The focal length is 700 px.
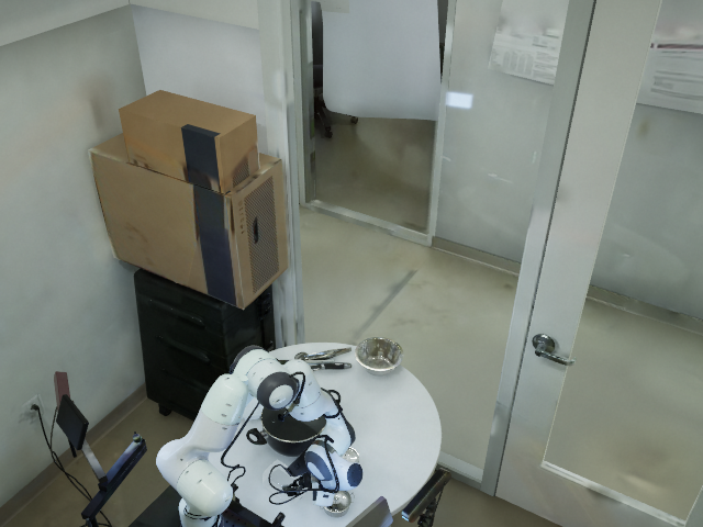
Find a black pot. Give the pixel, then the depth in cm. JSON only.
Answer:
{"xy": [277, 445], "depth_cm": 245.4}

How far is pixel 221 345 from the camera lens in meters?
3.013

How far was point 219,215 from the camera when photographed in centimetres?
262.7

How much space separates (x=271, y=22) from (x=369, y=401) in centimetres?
147.1

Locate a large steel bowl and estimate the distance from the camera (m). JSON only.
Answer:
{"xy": [379, 358], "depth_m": 2.920}

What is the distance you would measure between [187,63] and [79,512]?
204.4cm

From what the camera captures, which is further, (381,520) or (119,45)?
(119,45)

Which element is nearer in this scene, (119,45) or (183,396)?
(119,45)

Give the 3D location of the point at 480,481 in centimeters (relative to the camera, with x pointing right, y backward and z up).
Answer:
(59.9, -323.3, -101.3)

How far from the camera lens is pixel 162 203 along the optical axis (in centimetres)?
277.0

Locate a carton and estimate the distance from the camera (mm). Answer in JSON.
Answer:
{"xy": [224, 247], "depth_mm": 2709}

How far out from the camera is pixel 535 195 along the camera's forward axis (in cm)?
232.3

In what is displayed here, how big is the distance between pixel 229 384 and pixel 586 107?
131.6cm

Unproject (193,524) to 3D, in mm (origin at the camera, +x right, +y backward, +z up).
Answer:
(-429, -1896, -711)

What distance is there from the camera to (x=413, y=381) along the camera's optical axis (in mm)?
2815

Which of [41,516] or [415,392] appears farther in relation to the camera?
[41,516]

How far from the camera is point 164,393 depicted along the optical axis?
3494 mm

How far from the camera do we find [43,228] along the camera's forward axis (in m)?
2.799

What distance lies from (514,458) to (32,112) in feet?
7.876

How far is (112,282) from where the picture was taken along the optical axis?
127.40 inches
